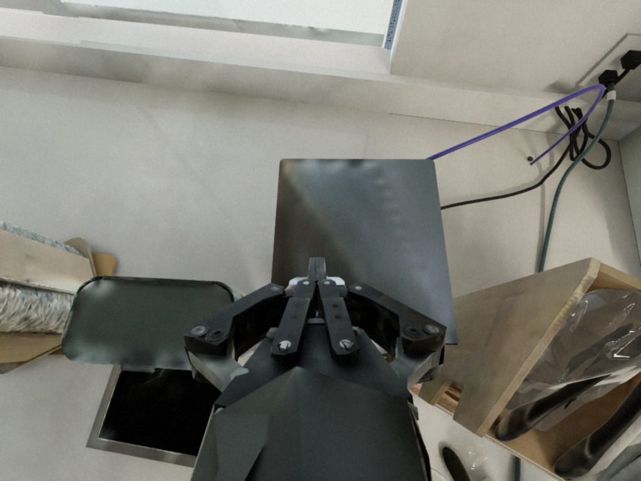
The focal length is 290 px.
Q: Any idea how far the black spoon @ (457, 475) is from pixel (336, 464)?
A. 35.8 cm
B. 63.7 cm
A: B.
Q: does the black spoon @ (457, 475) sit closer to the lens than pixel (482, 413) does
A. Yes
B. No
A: B.
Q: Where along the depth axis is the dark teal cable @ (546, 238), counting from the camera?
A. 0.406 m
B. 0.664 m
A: B.
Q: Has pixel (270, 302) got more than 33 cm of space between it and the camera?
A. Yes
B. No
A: B.
